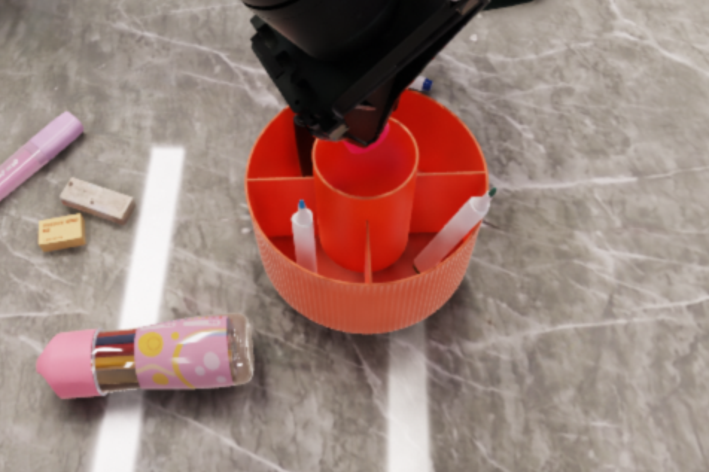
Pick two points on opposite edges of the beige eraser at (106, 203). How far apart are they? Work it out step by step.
Actual size: about 5.7 cm
Edges: (64, 189), (132, 212)
Size in pixels = sqrt((132 - 64)^2 + (212 - 189)^2) = 72 px
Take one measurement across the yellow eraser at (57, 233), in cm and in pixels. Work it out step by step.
Actual size: about 3.4 cm
Edges: (38, 237), (84, 228)
Size in pixels = sqrt((84 - 38)^2 + (237 - 228)^2) = 47 px
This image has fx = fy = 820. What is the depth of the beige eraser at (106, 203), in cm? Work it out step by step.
Depth = focal length * actual size / size in pixels = 820 * 5.7 / 72 = 64.9 cm
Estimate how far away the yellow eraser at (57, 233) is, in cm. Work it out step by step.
Depth = focal length * actual size / size in pixels = 820 * 3.4 / 47 = 59.3 cm
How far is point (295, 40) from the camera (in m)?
0.36
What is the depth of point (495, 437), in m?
0.51
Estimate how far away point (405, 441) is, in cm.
51.1
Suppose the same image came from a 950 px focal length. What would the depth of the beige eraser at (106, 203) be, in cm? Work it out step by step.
Depth = focal length * actual size / size in pixels = 950 * 5.7 / 72 = 75.2 cm
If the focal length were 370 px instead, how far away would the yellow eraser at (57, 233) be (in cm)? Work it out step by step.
Depth = focal length * actual size / size in pixels = 370 * 3.4 / 47 = 26.8 cm
